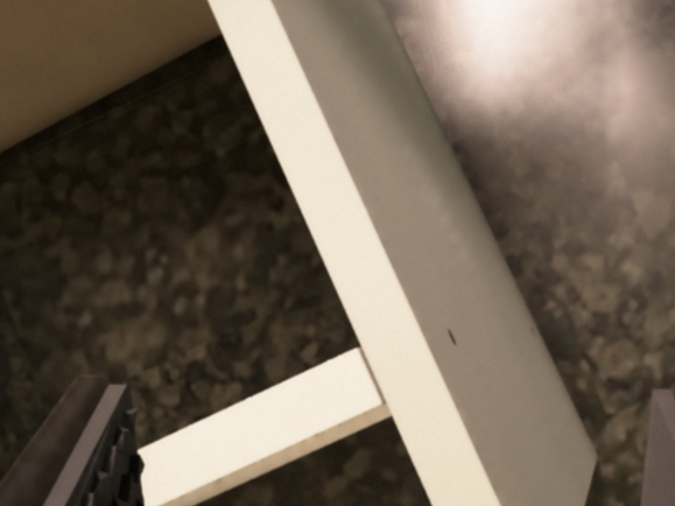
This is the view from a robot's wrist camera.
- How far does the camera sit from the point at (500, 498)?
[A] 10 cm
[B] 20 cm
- [B]
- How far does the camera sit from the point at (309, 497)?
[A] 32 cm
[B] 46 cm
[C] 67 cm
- [B]
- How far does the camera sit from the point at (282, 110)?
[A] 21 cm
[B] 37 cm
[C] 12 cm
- [A]
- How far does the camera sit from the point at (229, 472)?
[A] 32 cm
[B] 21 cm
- [B]
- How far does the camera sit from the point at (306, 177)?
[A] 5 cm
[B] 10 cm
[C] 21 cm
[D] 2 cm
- [C]
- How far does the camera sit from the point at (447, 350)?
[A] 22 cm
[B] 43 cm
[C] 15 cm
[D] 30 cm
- [A]
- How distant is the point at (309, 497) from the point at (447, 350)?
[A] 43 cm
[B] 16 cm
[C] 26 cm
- [C]
